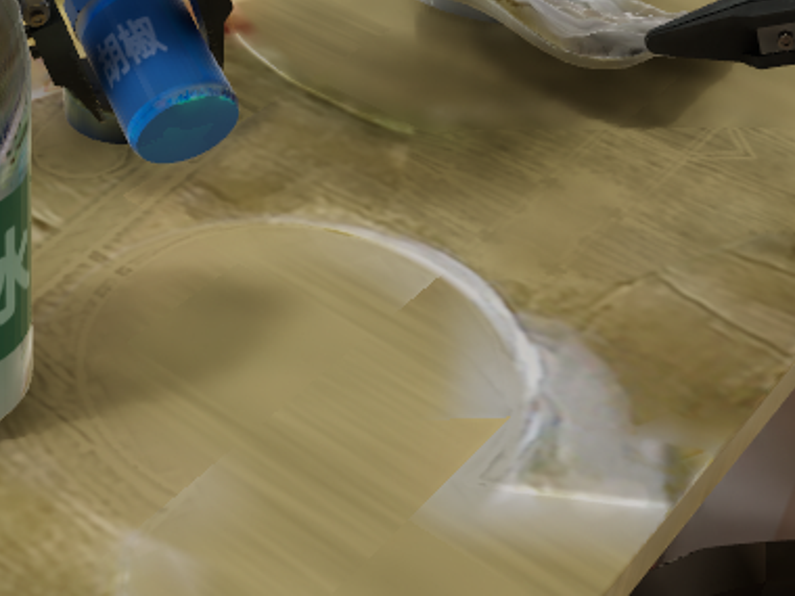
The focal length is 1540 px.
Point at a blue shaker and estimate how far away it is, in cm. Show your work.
Position in the image: (126, 11)
Edge pixels: (100, 81), (200, 31)
Apparent span = √((200 − 100)² + (81 − 31)²) = 112 px
Physical span ≈ 4.1 cm
Distance from the camera = focal length × physical span / apparent span = 1540 × 4.1 / 112 = 56.4 cm
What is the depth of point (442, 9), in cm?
72.0
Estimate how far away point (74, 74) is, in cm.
54.7
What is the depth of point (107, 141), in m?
0.615
